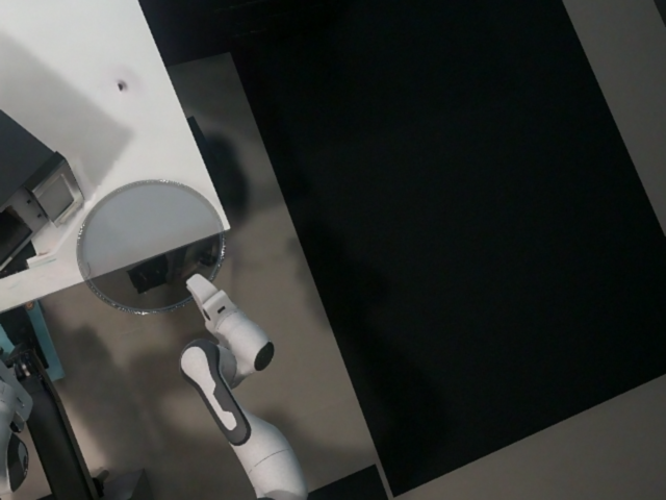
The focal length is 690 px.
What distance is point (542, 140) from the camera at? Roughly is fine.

That's 3.0 m.

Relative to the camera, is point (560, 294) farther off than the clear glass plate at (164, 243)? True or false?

True.

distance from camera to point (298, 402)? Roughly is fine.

Somewhere near 2.6 m.

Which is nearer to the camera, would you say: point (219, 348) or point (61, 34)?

It looks like point (219, 348) is nearer.

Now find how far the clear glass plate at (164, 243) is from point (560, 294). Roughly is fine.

That's roughly 1.8 m.

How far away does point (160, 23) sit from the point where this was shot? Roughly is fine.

The depth is 2.3 m.

